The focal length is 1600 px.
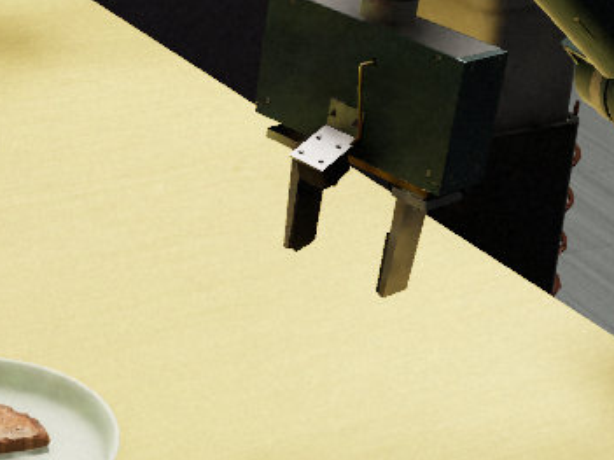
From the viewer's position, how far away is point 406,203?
0.95 m

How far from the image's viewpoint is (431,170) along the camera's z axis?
0.93 metres

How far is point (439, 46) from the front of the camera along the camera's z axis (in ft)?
3.02

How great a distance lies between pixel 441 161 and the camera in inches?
36.43

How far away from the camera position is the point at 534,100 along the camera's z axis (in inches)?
60.73

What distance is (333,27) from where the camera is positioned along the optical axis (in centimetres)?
95.9

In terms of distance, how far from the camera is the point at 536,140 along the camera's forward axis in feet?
5.09

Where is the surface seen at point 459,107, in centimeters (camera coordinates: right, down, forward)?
(8.7, -7.0, 91.3)

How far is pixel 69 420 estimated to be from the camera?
1.10 metres

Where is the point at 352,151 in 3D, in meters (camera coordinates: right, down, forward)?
(0.028, -0.048, 0.970)

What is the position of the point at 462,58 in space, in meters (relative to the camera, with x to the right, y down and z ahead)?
(0.088, -0.096, 0.905)

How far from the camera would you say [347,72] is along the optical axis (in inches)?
37.75
